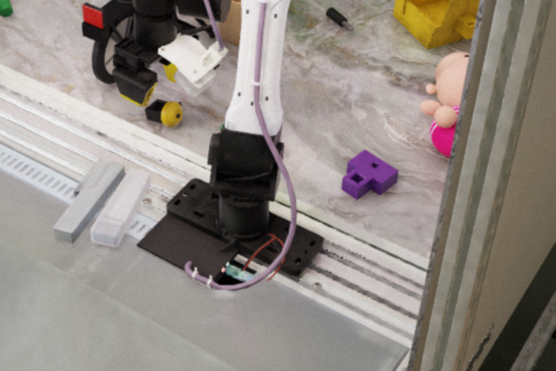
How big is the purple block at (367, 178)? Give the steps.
Physical span ≈ 6.1 cm
Opposite edges: (347, 166), (386, 190)
Span in the image = √((386 − 347)² + (190 − 166)²) = 46 px
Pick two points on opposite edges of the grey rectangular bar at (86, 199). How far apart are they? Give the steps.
Physical span ≈ 4.4 cm
Opposite edges: (73, 189), (99, 209)
Span in the image = √((99 − 73)² + (209 − 189)²) = 33 px
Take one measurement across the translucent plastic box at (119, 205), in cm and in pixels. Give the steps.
Physical span ≈ 3.7 cm
Opposite edges: (109, 200), (134, 214)
Span in the image = √((134 − 109)² + (214 − 200)²) = 29 px
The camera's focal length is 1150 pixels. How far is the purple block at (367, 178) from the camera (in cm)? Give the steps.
Depth = focal length × physical span / span in the image = 1150 × 6.1 / 46 = 152.5 cm
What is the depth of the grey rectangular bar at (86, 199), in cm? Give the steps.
Depth = focal length × physical span / span in the image = 1150 × 4.4 / 33 = 153.3 cm
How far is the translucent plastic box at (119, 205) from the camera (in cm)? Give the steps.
Depth = focal length × physical span / span in the image = 1150 × 3.7 / 29 = 146.7 cm
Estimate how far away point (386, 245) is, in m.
1.459
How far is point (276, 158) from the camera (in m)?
1.349
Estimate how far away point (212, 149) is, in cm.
139.6
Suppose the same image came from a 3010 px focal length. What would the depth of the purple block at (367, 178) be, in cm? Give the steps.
Depth = focal length × physical span / span in the image = 3010 × 6.1 / 46 = 399.2 cm
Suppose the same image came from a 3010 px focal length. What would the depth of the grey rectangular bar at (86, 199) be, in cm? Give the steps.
Depth = focal length × physical span / span in the image = 3010 × 4.4 / 33 = 401.3 cm
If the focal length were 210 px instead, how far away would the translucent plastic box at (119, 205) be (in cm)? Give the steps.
Depth = focal length × physical span / span in the image = 210 × 3.7 / 29 = 26.8 cm
